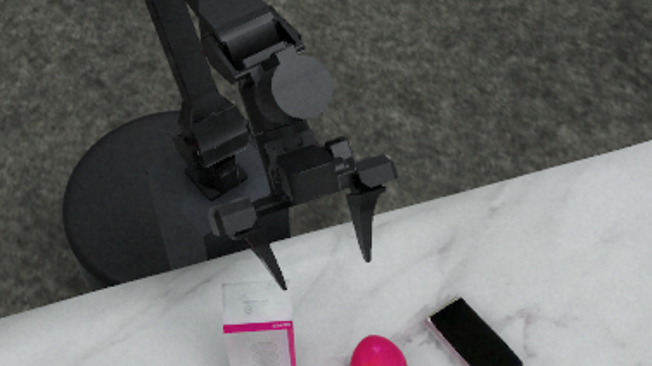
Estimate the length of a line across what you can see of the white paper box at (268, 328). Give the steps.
Real size ≈ 7.8 cm
Edge pixels: (223, 332), (294, 327)
Apparent size = √((294 - 223)² + (332 - 327)²) = 71 px
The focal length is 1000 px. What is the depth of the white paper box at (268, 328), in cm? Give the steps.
Depth = focal length · real size / apparent size = 1000 · 7.8 / 71 = 109.9 cm
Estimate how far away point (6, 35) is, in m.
2.53
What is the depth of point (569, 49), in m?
2.40
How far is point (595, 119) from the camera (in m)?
2.28
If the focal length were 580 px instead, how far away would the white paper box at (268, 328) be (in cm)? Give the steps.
Depth = focal length · real size / apparent size = 580 · 7.8 / 71 = 63.7 cm
